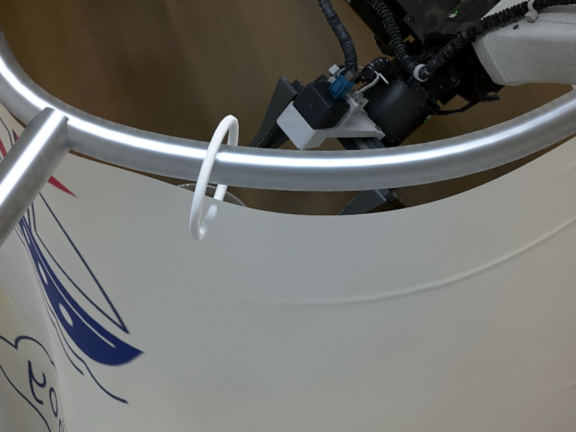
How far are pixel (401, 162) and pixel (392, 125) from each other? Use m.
Approx. 0.79 metres
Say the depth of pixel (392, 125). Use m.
Approx. 1.52 metres
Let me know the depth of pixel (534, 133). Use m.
Approx. 0.74 metres
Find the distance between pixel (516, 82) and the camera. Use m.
Approx. 1.42 metres
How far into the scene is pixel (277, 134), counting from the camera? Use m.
Approx. 1.58 metres
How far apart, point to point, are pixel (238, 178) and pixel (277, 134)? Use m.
Approx. 0.85 metres
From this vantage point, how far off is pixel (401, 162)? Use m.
Approx. 0.73 metres
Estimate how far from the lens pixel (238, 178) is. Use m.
Approx. 0.73 metres
